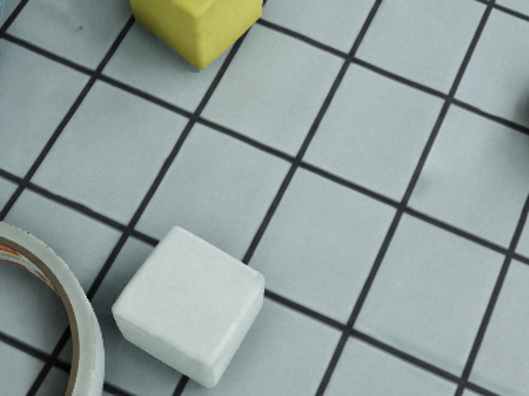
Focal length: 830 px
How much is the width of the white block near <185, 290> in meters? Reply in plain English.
The white block near <185, 290> measures 0.037 meters across.

